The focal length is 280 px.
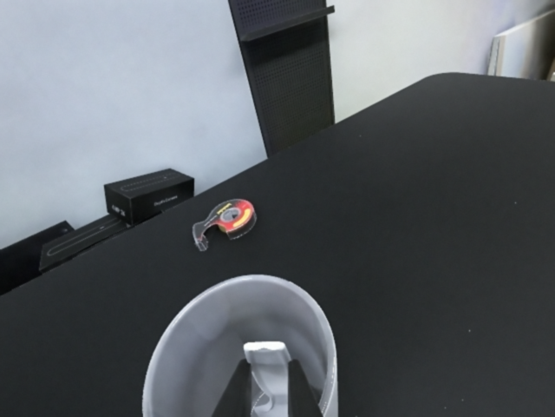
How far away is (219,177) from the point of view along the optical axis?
94.7 cm

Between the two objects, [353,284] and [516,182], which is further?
[516,182]

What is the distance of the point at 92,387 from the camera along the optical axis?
0.835 feet

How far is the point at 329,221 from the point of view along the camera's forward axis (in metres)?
0.36

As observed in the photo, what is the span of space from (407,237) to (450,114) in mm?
329

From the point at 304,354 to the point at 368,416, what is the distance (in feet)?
0.23

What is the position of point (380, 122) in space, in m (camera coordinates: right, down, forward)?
(0.199, -0.167, 0.539)

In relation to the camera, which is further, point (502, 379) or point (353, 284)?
point (353, 284)

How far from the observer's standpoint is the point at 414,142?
459 millimetres

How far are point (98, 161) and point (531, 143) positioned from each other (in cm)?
90.3

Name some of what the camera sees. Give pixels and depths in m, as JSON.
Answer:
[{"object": "clear tape dispenser", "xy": [228, 217], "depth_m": 0.394}, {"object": "black box", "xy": [90, 232], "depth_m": 0.679}]

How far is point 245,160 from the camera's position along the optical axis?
3.178 feet

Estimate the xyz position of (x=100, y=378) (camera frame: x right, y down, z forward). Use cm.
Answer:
(-16.5, 15.8, 25.9)

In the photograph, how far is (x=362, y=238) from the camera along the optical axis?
0.33 m

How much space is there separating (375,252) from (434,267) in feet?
0.19

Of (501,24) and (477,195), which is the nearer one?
(477,195)

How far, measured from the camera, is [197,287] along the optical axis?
319mm

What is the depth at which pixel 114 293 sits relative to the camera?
337 millimetres
